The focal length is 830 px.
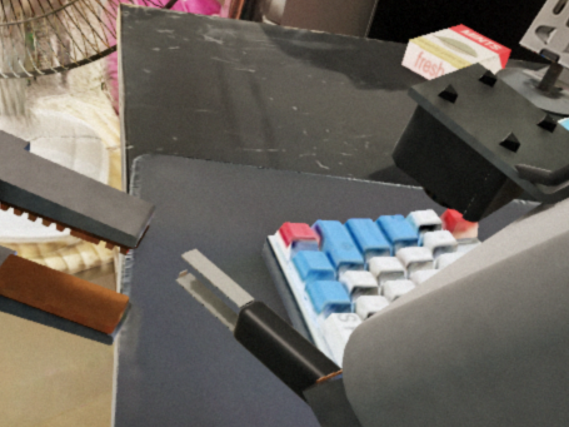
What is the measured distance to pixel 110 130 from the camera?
106.8 cm

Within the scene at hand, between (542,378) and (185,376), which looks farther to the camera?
(185,376)

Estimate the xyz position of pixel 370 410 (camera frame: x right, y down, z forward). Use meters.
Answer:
(0.013, 0.029, 0.122)

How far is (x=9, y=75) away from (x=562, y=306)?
0.764 m

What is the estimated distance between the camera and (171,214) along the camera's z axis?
0.459 meters

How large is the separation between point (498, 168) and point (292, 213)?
0.330 m

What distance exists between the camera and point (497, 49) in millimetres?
734

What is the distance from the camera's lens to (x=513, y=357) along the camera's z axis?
0.102 m

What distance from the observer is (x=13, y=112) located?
0.962 m

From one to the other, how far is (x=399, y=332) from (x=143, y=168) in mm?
388

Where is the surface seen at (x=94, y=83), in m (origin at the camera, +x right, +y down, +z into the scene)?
(-0.259, -0.178, 1.139)

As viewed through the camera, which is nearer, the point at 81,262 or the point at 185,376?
the point at 185,376

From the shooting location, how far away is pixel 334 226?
437 mm

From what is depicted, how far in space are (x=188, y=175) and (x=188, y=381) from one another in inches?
6.44

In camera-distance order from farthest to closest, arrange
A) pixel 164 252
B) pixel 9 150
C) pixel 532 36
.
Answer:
1. pixel 532 36
2. pixel 164 252
3. pixel 9 150

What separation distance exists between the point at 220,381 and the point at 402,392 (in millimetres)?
258

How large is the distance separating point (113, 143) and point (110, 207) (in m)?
0.842

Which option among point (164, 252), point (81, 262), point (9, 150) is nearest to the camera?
point (9, 150)

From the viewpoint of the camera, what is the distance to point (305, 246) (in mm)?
422

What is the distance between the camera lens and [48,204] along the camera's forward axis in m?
0.219

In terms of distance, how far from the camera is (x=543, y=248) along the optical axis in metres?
0.103

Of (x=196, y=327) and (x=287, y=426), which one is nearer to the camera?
(x=287, y=426)

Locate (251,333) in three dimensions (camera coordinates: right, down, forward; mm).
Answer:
(-9, 34, 238)
